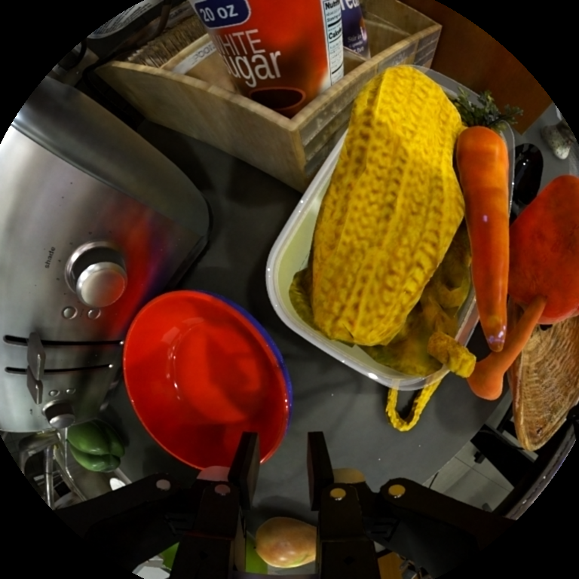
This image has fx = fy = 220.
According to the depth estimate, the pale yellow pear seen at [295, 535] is 12.0 centimetres from the camera.
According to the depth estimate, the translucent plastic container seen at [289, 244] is 12.2 centimetres from the camera.
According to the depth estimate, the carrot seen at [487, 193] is 7.5 centimetres from the camera.
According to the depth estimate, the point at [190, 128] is 17.7 centimetres from the camera.
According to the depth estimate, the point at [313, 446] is 7.8 centimetres from the camera.
